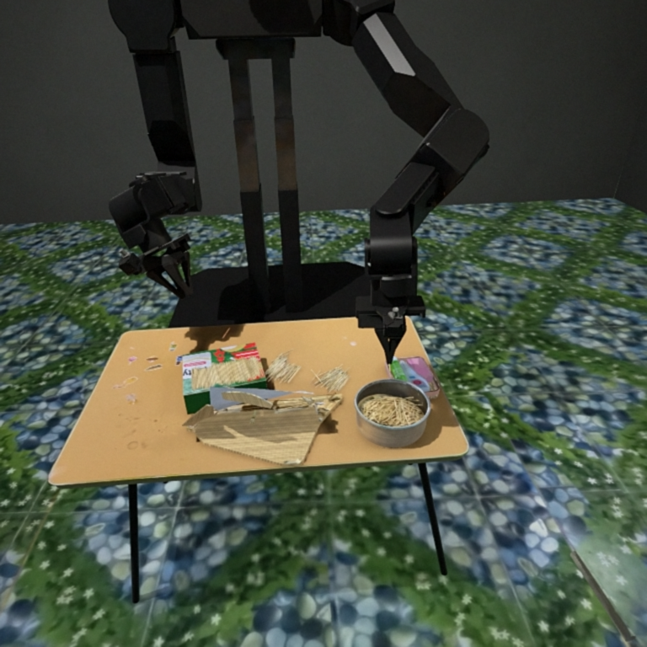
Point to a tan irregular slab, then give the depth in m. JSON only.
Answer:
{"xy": [248, 426], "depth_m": 0.763}

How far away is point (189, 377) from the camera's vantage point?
2.675 feet

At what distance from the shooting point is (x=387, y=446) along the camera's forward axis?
724 mm

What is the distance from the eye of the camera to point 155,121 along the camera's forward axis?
1.004 meters

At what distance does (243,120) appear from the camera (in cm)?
111.0

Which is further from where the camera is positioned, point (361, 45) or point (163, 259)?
point (361, 45)

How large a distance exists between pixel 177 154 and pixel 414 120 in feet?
1.760

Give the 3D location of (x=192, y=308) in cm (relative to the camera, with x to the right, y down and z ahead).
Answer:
(-38.3, -4.3, 140.6)

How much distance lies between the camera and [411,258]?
669 mm

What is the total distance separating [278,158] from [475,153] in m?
0.523

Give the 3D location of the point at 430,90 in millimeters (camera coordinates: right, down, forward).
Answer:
(192, -419, 863)

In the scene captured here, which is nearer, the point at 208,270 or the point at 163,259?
the point at 163,259

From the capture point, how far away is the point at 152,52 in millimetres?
923

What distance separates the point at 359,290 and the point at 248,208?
44.8 centimetres

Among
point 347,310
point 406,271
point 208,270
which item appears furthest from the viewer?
point 208,270

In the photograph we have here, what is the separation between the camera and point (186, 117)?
1.033 m

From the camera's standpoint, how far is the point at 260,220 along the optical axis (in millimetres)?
1230

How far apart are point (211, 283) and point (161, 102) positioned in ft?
2.142

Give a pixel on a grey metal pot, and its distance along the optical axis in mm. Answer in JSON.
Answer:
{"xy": [379, 386], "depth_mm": 794}
